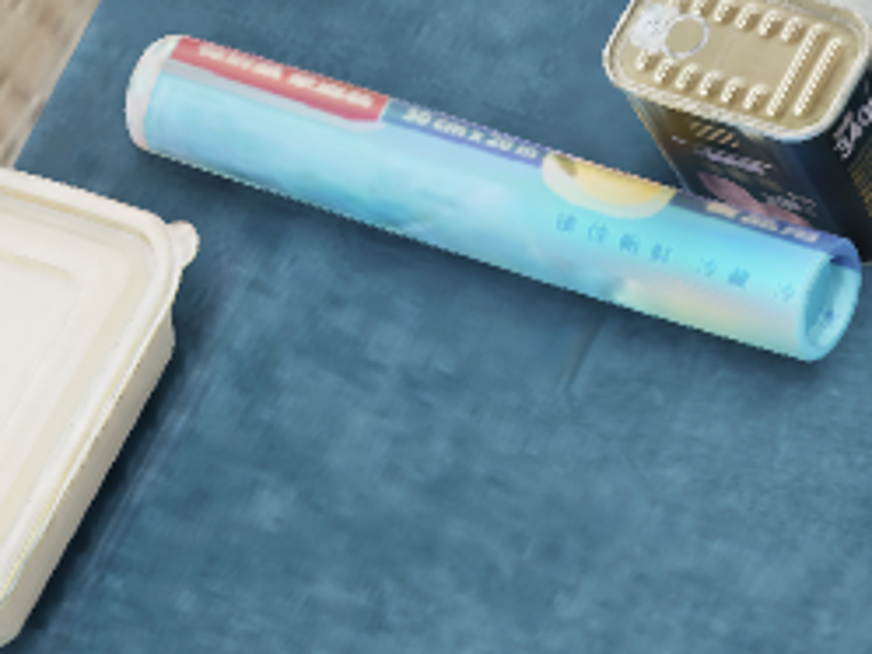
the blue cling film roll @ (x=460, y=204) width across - 5 centimetres
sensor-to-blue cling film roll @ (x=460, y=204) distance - 178 centimetres
